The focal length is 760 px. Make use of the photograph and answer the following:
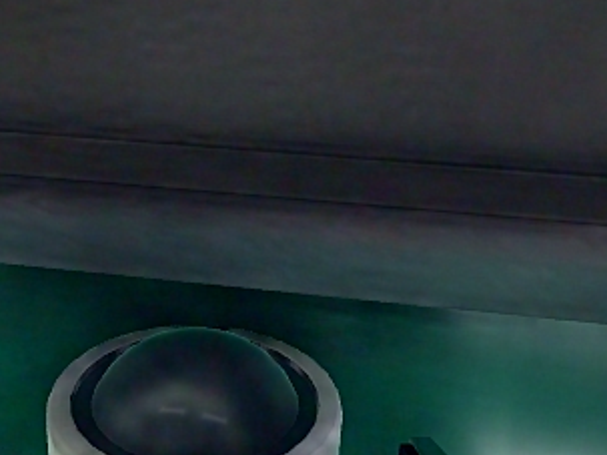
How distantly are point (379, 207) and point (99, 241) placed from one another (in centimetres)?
4.3

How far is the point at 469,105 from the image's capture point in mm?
132

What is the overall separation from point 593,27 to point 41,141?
96 millimetres

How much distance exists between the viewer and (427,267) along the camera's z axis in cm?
11.5

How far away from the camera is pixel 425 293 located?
11.6 centimetres

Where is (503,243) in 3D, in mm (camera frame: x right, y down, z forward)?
(28, 2, 113)

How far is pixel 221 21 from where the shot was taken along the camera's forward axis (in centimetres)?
13.0

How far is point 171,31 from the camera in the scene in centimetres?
13.1

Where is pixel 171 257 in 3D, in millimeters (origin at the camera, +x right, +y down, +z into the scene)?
(-21, 5, 117)

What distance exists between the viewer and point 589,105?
0.430 ft

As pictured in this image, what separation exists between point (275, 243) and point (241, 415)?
3.1cm

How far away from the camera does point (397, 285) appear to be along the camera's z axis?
116mm

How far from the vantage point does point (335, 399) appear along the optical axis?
139 millimetres

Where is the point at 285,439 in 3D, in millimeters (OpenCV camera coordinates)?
(-3, 35, 129)

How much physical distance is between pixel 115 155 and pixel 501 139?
0.066m

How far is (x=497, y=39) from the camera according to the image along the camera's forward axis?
128 mm
